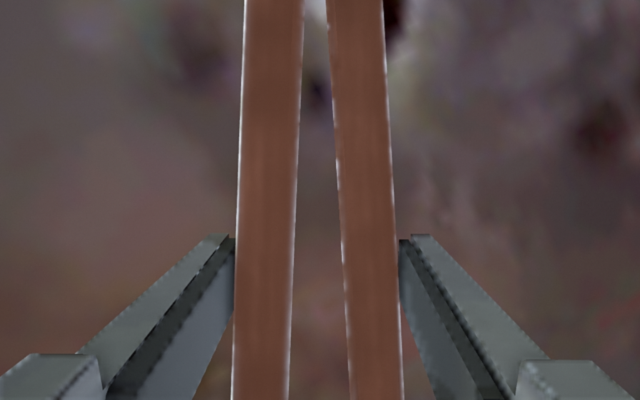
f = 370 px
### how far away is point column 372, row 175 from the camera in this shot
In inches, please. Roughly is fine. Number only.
3

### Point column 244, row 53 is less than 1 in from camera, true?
no

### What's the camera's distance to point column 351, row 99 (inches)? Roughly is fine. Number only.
3

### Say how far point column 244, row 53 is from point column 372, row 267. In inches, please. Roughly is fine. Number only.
2

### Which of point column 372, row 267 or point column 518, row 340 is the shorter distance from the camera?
point column 518, row 340

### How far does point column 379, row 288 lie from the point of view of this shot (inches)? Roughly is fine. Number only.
3

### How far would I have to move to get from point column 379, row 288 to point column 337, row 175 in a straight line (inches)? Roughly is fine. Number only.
1

